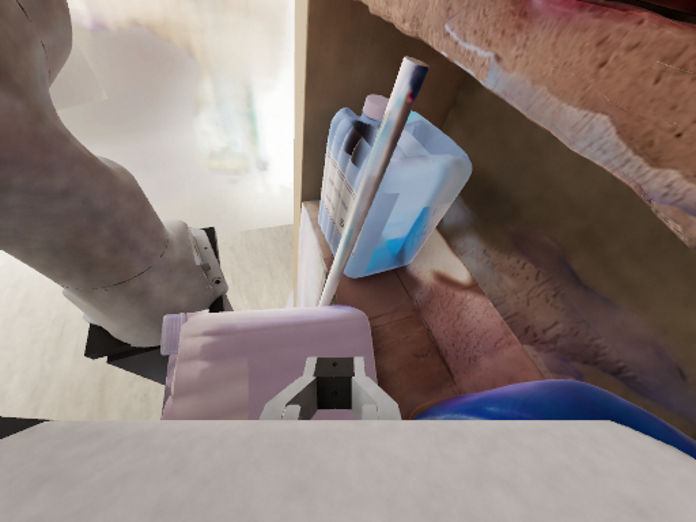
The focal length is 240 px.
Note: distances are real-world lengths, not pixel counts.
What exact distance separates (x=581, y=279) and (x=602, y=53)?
1.325 feet

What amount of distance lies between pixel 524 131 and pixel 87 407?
1581 mm

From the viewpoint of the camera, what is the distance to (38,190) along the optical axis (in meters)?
0.144

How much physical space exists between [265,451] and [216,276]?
40.2cm

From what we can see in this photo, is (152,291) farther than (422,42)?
No

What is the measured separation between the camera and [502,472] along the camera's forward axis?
0.061m

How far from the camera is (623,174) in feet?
0.262

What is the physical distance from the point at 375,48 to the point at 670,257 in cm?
48.4

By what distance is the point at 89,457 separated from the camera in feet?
0.211

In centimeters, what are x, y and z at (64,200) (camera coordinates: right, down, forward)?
(-19.3, -4.1, 16.3)

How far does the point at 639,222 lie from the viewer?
298 mm

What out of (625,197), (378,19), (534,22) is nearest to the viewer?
(534,22)

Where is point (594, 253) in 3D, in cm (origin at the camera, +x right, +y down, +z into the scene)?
(35.3, -1.1, 34.2)

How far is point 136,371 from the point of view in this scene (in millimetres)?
388

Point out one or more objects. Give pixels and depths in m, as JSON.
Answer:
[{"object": "broom handle", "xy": [384, 150], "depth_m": 0.228}]

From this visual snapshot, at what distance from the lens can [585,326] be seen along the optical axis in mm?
368

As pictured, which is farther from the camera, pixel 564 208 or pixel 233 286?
pixel 233 286

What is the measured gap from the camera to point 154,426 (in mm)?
74
